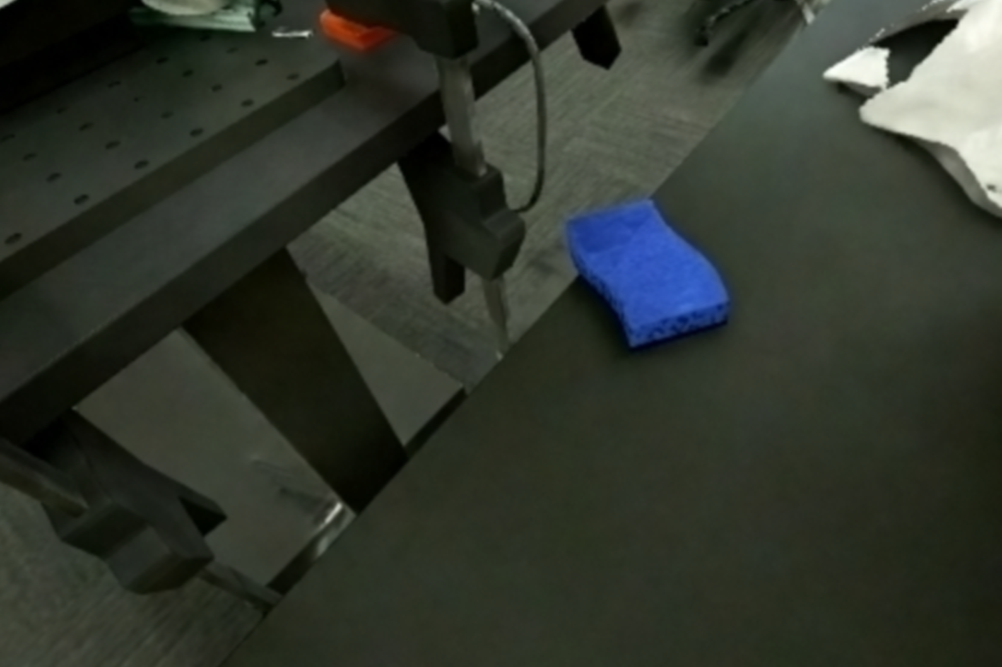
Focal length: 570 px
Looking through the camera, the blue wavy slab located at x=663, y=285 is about 35.0 cm away.
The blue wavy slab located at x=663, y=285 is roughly 6.6 cm across.
